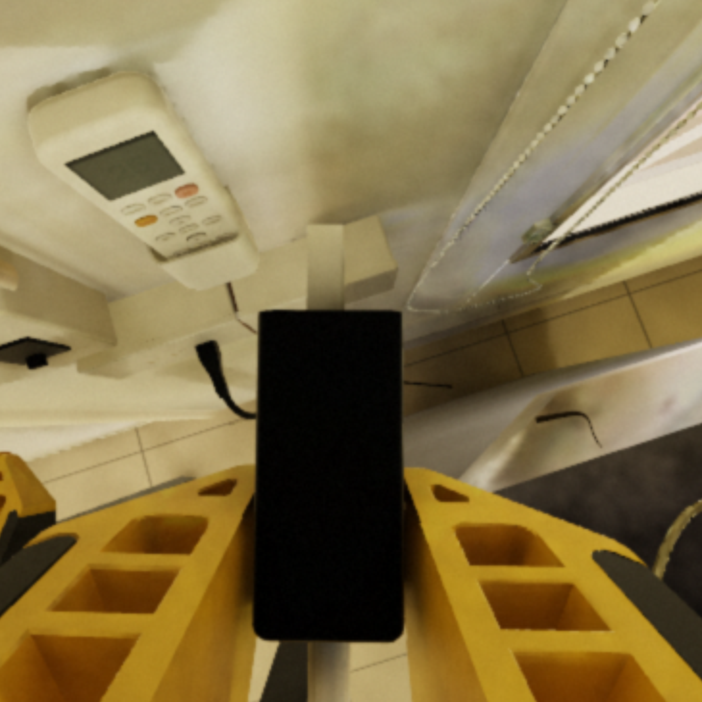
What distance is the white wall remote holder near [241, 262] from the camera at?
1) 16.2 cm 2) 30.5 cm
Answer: 2
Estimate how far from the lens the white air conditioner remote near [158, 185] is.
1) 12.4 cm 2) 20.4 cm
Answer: 2
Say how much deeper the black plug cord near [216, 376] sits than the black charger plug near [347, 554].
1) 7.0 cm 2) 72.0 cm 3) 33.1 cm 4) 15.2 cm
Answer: 3
